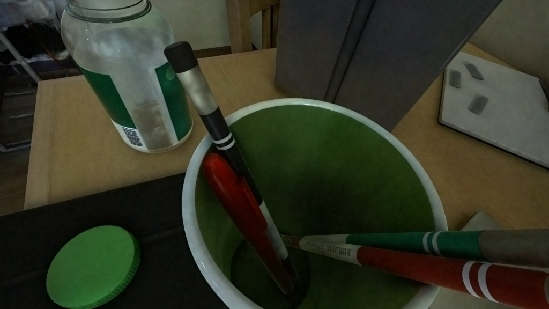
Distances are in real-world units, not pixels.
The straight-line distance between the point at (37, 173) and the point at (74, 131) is 5.9 centimetres.
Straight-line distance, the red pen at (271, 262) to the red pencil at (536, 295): 10.5 centimetres.
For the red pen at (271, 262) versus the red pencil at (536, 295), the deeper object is the red pen.
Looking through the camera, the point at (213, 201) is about 10.1 centimetres away.
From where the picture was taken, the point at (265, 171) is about 13.6 centimetres away.
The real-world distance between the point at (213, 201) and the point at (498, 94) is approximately 56.7 centimetres.
